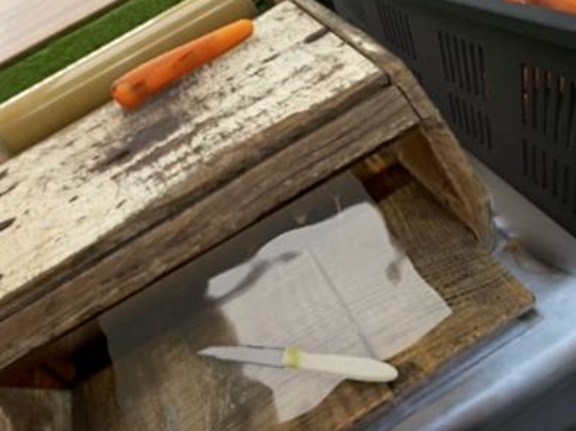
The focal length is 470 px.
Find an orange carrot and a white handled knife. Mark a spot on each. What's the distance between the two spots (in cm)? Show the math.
Orange carrot: pixel (231, 37), depth ≈ 57.4 cm
White handled knife: pixel (256, 355), depth ≈ 46.0 cm
Gap across the image ≈ 35.2 cm
Depth gap = 57.4 - 46.0 = 11.4 cm
Total distance = √(gap across the image² + depth gap²) = √(35.2² + 11.4²) = 37.0 cm
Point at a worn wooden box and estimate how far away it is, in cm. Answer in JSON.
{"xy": [100, 192], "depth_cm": 47.9}
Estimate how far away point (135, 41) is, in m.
0.684
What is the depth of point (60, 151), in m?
0.567
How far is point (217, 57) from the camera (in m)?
0.586
